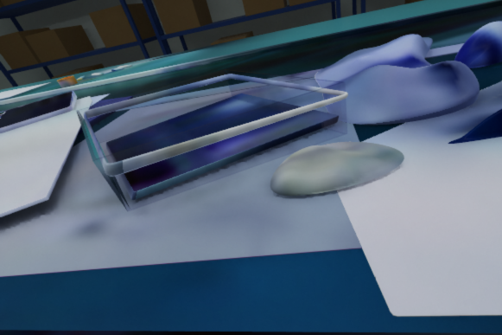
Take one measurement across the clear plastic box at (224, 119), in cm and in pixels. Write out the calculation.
Actual span ≈ 19.6 cm
Endpoints: (94, 163), (340, 81)
Span in pixels = √((340 − 94)² + (163 − 81)²) = 259 px
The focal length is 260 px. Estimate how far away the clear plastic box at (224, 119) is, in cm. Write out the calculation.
Depth = focal length × actual span ÷ span in pixels = 260 × 19.6 ÷ 259 = 19.7 cm
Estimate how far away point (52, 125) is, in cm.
43.5
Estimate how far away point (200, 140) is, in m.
0.191
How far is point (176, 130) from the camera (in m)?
0.314
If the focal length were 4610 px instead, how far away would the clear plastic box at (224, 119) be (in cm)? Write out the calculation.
Depth = focal length × actual span ÷ span in pixels = 4610 × 19.6 ÷ 259 = 348.9 cm
